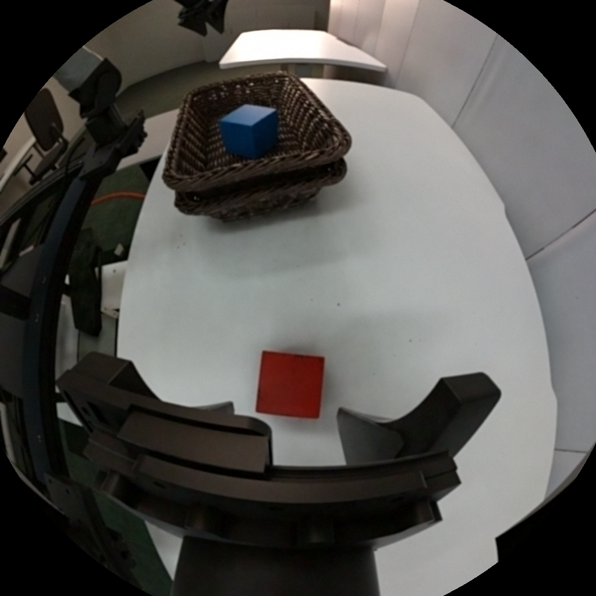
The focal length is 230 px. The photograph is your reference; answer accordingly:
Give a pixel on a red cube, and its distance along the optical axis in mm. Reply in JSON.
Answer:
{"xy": [297, 375], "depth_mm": 169}

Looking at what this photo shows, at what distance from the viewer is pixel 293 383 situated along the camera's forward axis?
0.547ft

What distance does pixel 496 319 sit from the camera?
0.240 meters

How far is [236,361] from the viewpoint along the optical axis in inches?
8.59

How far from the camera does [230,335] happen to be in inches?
8.89

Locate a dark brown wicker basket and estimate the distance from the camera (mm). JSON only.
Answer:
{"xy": [295, 189], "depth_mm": 209}

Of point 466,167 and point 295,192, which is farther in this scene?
point 466,167

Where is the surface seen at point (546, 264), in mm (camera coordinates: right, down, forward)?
(471, -64, 244)

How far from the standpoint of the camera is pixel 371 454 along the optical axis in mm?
82

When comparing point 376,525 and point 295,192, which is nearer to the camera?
point 376,525

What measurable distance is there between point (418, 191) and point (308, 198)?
0.191 meters

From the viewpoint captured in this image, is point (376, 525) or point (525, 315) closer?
point (376, 525)

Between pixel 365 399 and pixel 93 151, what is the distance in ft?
1.834

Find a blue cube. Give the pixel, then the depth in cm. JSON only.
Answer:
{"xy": [248, 133], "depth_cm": 20.3}

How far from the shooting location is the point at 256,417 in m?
0.202

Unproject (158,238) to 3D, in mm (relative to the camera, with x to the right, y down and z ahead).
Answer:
(-187, -80, 260)

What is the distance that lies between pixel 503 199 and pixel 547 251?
15.1cm

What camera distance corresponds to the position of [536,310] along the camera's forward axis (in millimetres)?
248

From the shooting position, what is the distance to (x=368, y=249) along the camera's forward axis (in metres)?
0.262

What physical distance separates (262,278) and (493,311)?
32.3 centimetres
